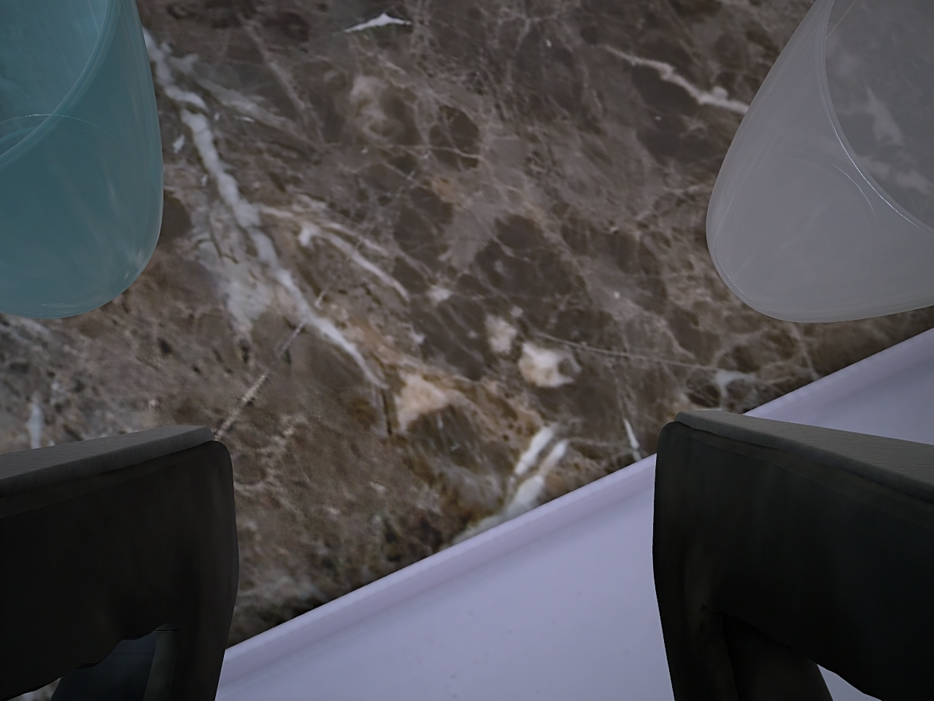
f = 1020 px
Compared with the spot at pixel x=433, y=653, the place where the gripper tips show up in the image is higher.
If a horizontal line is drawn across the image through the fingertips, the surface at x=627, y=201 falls above it.
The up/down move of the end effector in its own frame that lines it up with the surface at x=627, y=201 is 1.1 inches down.
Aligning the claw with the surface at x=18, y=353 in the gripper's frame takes 4.5 inches left and 2.3 inches down.
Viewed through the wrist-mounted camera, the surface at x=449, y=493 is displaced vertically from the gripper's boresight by 3.7 inches down.
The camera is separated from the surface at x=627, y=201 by 11.5 inches.
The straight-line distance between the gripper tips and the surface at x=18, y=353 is 8.3 inches.
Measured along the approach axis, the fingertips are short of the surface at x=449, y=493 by 6.3 inches.
